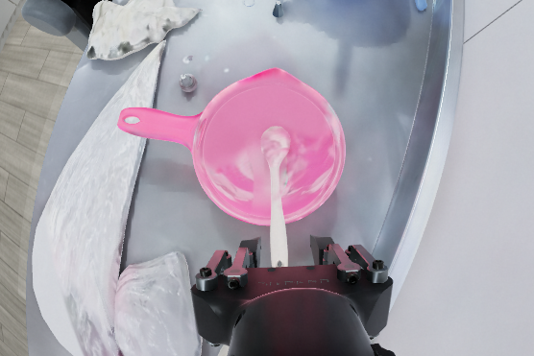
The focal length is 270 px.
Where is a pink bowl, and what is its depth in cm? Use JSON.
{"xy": [233, 120], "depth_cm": 34.9}
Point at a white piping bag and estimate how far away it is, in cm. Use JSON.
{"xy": [77, 216], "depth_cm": 35.0}
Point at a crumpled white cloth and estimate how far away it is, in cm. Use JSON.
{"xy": [146, 20], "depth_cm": 34.3}
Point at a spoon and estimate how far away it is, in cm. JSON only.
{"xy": [270, 146], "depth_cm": 34.5}
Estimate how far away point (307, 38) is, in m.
0.366
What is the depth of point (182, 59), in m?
0.371
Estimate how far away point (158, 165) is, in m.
0.374
